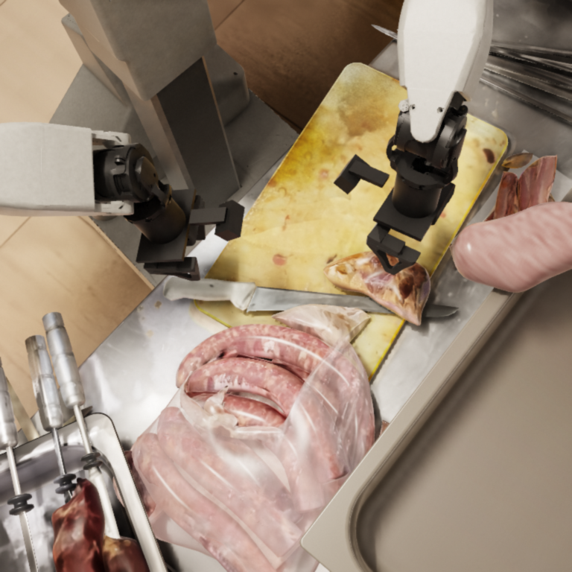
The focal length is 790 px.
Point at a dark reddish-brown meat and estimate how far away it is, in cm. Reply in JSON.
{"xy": [74, 518], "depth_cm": 98.8}
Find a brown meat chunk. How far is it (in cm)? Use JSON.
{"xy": [366, 278], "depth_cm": 113.6}
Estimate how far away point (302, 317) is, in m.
1.131
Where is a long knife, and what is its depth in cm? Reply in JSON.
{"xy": [239, 292], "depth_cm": 115.9}
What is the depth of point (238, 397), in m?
1.080
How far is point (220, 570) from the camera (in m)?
1.074
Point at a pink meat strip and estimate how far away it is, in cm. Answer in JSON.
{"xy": [542, 179], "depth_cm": 117.7}
